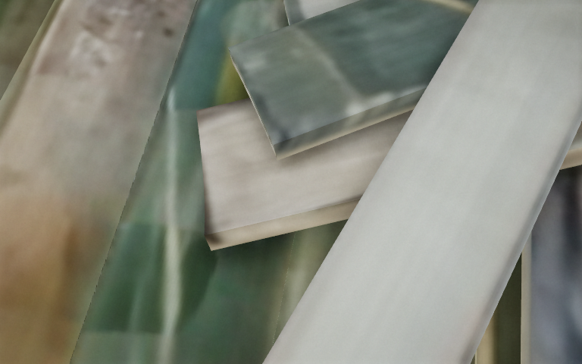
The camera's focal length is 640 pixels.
Work out which of the surface at (443, 78) and the surface at (65, 63) is closer to the camera.
(1) the surface at (65, 63)
(2) the surface at (443, 78)
Answer: (2)
Does the surface at (177, 187) fall at a range of less than 10 cm from the camera?
(1) Yes
(2) No
Answer: (2)
At what distance from the camera does the surface at (224, 345) appear?
(1) 9.3 cm
(2) 17.5 cm
Answer: (2)
Need depth of the surface at (189, 171) from the camera.
(1) 20.3 cm
(2) 43.3 cm
Answer: (1)
Find out if the surface at (557, 15) is farther than 10 cm from the camera
(1) Yes
(2) No
Answer: (1)
From the camera, how far is the surface at (298, 31)?
(1) 20.5 cm
(2) 11.0 cm
Answer: (1)
